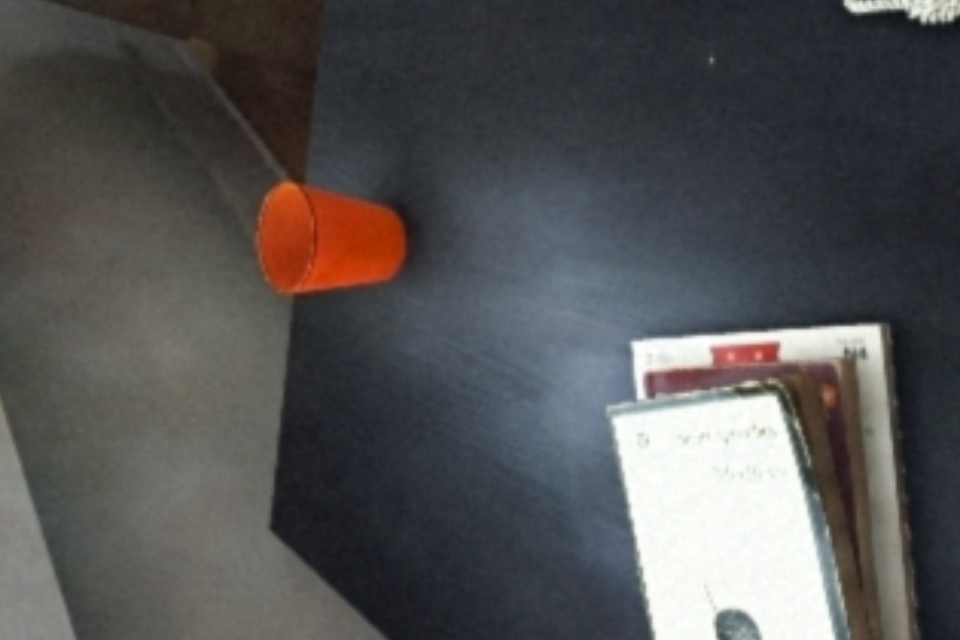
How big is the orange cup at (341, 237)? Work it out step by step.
Physical size ≈ 10.4 cm
Edge pixels: (259, 237), (405, 237)
Apparent size = 405 − 259 = 146 px
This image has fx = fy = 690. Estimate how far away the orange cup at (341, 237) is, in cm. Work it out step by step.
Depth = focal length × physical size / apparent size = 690 × 10.4 / 146 = 49.2 cm
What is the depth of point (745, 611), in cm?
31.0
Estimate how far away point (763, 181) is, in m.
0.345
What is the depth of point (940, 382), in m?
0.297
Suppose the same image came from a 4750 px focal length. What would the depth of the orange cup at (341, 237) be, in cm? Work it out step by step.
Depth = focal length × physical size / apparent size = 4750 × 10.4 / 146 = 338.4 cm
